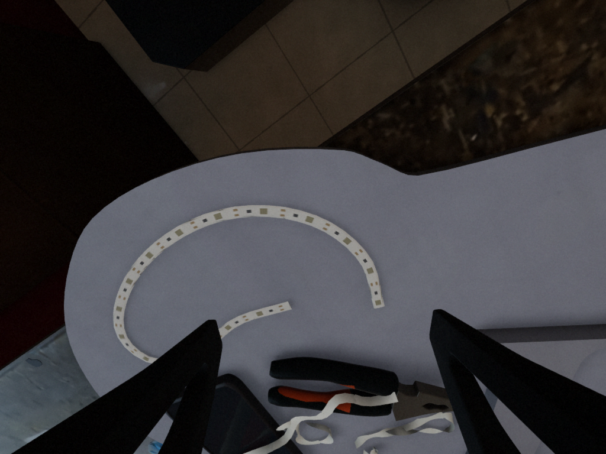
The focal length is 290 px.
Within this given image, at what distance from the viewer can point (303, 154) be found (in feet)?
0.551

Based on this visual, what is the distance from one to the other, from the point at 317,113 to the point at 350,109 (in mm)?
121

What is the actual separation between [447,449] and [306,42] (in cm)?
110.4

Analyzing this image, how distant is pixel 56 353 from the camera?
25.4 cm

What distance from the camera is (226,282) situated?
20.9 centimetres

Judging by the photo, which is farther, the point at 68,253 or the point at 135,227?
the point at 68,253

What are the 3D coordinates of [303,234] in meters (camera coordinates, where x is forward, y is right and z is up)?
(0.191, 0.001, -0.005)

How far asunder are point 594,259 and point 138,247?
31.1 cm

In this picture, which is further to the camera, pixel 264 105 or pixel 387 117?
pixel 264 105

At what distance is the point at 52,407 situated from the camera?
0.946 feet

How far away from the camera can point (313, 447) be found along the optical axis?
11.87 inches

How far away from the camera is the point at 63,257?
0.514 metres

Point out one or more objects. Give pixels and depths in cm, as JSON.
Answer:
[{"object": "curled ribbon scrap", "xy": [298, 437], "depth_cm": 29.1}, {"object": "white led strip", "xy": [223, 216], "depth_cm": 18.4}, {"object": "white ribbon scrap", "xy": [401, 430], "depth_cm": 27.9}]

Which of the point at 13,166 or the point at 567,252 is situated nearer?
the point at 567,252

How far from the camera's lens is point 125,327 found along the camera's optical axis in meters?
0.230

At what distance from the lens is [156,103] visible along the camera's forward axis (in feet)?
3.514

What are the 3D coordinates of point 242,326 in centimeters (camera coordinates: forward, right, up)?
(22.8, -4.7, -7.9)

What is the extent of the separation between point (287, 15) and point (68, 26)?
702 mm
